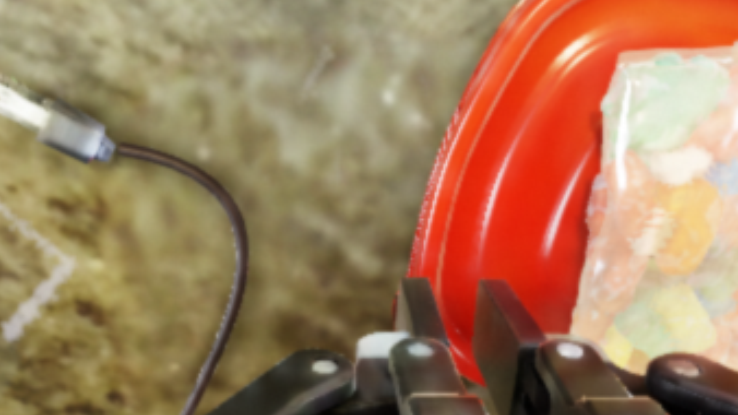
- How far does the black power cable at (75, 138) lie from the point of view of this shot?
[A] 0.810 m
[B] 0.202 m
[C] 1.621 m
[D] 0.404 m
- B
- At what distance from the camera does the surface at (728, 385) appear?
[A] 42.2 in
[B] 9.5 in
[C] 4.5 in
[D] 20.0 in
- C
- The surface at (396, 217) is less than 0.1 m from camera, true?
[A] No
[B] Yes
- A
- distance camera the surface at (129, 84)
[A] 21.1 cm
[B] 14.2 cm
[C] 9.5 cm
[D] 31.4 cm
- A
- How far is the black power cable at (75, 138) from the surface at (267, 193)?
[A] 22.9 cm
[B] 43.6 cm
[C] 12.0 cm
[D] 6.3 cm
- D
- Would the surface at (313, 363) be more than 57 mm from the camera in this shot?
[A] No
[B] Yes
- B
